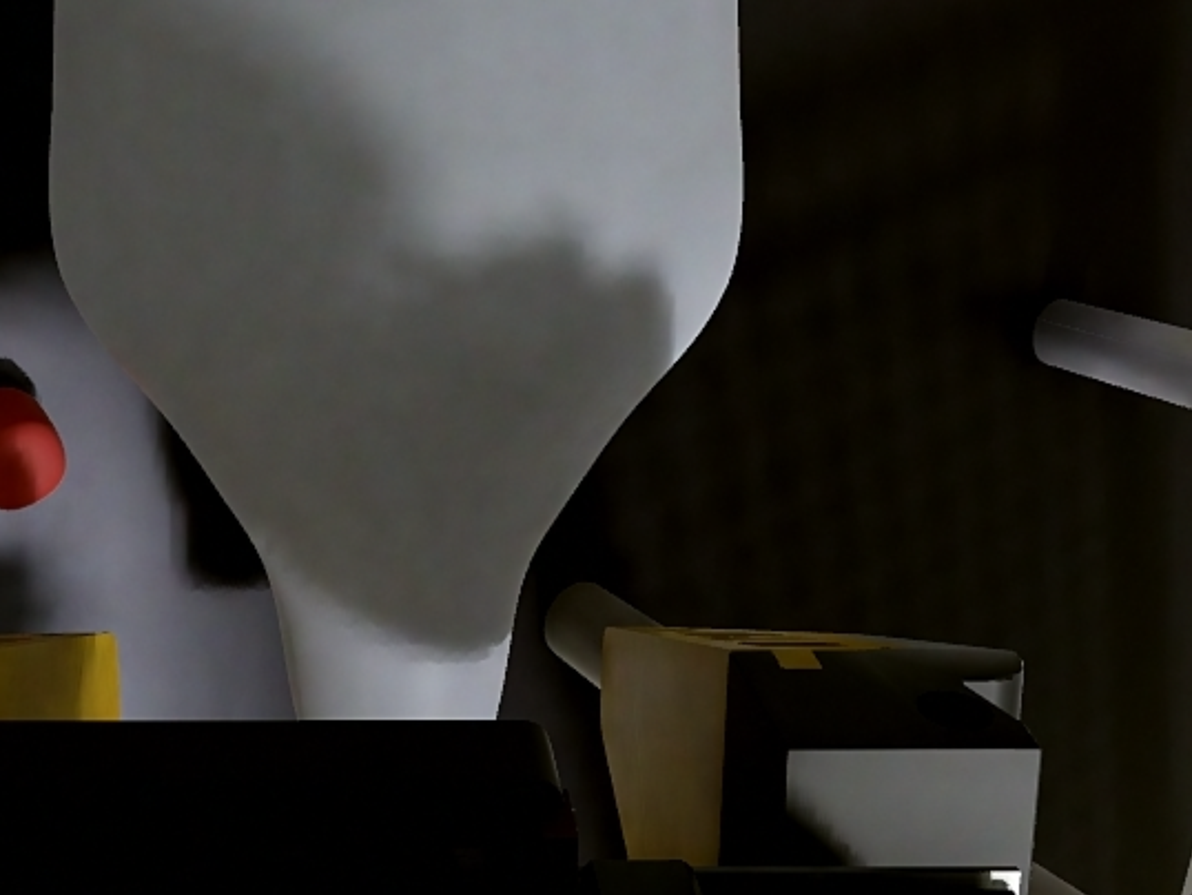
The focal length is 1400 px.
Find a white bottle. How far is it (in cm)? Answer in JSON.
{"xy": [351, 142], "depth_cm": 14.5}
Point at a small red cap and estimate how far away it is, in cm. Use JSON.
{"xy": [9, 475], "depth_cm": 20.2}
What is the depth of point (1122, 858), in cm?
40.9
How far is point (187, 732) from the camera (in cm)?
10.1
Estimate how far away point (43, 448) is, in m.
0.20
